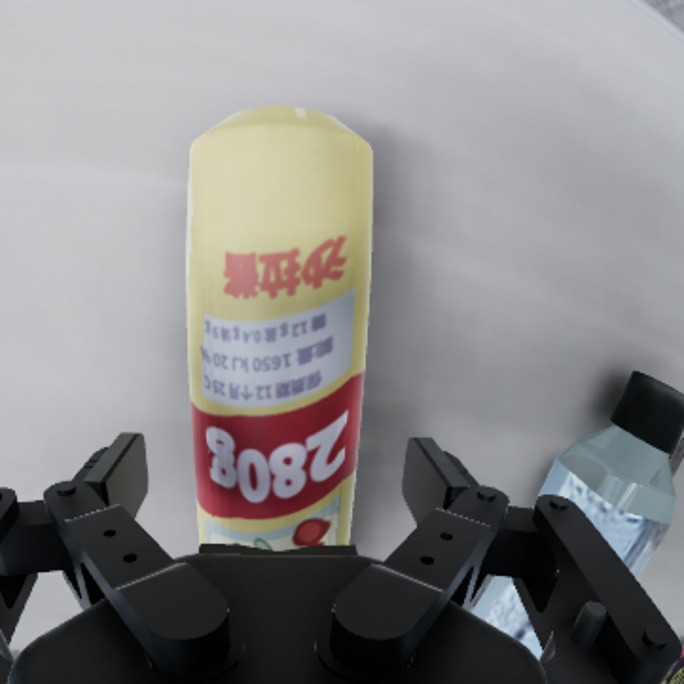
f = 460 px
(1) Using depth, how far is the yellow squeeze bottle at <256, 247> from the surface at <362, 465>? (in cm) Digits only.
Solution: 11.3
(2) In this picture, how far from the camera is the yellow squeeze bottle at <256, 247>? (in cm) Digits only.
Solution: 11.6
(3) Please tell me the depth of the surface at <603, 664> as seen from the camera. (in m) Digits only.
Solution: 0.058
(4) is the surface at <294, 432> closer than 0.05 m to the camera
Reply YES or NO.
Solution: NO
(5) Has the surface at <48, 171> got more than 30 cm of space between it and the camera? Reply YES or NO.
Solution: NO
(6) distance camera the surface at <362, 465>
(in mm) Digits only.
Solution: 193
